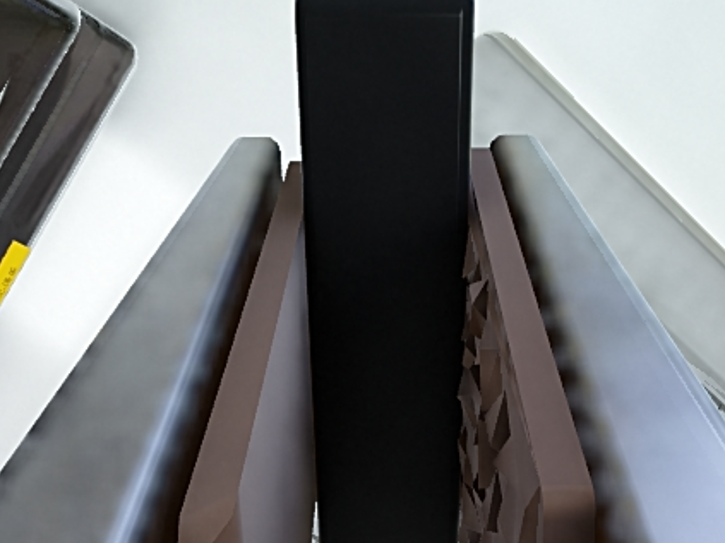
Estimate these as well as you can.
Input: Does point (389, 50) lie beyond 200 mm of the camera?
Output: No.
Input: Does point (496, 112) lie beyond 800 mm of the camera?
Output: No.
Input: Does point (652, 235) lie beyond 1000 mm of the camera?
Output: No.
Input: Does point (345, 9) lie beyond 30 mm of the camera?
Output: Yes.
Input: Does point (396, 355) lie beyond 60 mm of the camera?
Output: Yes.
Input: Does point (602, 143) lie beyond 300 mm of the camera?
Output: Yes.
